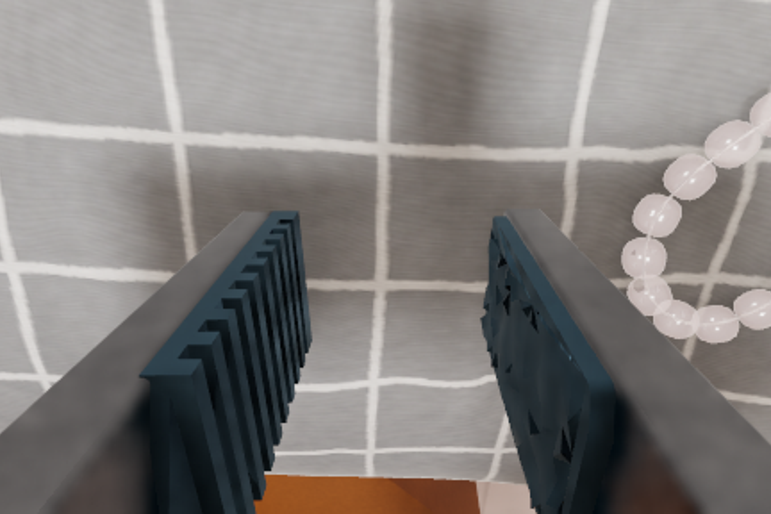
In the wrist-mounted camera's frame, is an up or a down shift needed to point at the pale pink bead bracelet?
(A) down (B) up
B
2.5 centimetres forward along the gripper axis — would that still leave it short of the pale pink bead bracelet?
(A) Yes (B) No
A
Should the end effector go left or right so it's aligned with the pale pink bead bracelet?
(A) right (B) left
A
